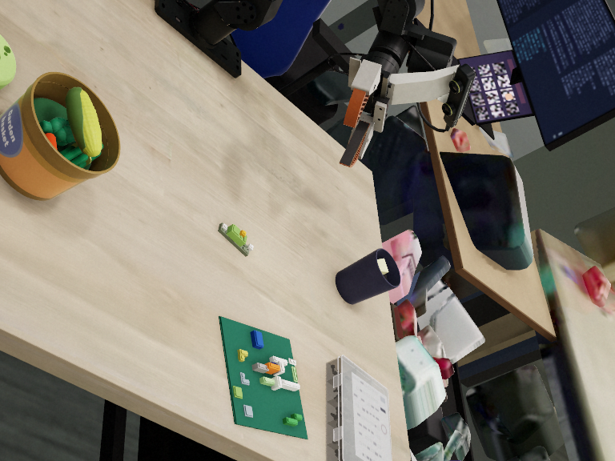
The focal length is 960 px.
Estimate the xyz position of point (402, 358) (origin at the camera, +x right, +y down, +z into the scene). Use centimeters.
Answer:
(18.6, 25.0, 188.9)

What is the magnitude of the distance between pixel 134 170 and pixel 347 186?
621mm

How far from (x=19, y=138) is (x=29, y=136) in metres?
0.015

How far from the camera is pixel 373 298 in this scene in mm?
1751

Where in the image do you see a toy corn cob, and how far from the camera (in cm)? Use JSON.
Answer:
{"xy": [80, 128], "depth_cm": 109.8}

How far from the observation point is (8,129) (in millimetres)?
1094

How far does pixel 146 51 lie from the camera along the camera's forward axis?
1490mm

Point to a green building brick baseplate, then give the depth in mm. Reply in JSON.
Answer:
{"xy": [268, 364], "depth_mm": 1357}

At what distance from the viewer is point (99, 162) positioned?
3.850ft

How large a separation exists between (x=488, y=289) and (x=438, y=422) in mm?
530

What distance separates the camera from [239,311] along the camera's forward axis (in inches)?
54.74

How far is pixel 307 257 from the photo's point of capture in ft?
5.311

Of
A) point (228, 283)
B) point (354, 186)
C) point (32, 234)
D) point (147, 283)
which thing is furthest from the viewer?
point (354, 186)

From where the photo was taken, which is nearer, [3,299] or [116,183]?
[3,299]

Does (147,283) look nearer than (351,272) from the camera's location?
Yes

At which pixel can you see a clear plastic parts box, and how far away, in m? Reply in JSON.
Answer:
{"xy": [369, 415], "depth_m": 1.494}

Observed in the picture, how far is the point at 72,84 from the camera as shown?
3.800 feet

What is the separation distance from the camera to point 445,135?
271.4 centimetres

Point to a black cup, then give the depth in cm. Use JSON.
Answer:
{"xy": [349, 282], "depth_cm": 163.8}

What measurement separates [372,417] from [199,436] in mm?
356

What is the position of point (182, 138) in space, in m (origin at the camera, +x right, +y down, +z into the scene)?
(-0.192, -0.142, 1.466)
